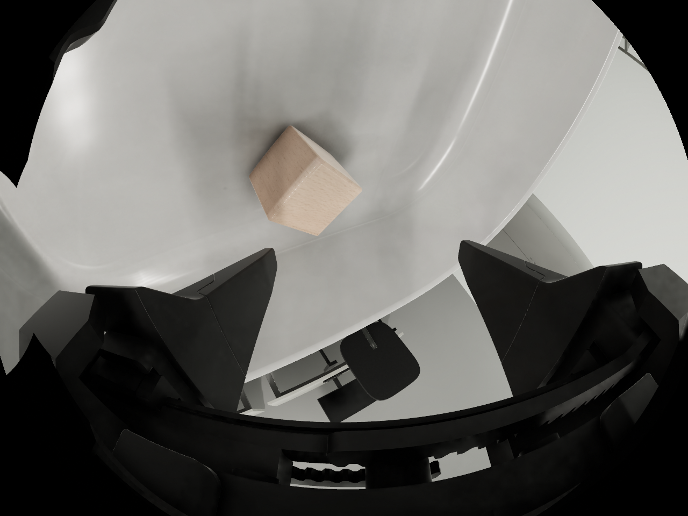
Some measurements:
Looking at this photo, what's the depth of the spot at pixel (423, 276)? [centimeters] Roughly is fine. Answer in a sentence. In this image, the depth of the spot at pixel (423, 276) is roughly 24 centimeters.
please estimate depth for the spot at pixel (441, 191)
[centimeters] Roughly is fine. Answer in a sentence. Along the camera's viewing axis, the spot at pixel (441, 191) is 25 centimeters out.
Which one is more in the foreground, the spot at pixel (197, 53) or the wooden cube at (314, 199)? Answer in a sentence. Of the wooden cube at (314, 199) and the spot at pixel (197, 53), the one nearer the lens is the spot at pixel (197, 53).
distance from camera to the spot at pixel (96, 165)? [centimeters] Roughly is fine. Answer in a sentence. The distance between the lens and the spot at pixel (96, 165) is 8 centimeters.
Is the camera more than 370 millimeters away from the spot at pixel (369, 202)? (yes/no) no
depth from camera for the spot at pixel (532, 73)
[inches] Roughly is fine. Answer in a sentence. The distance from the camera to the spot at pixel (532, 73) is 5 inches.
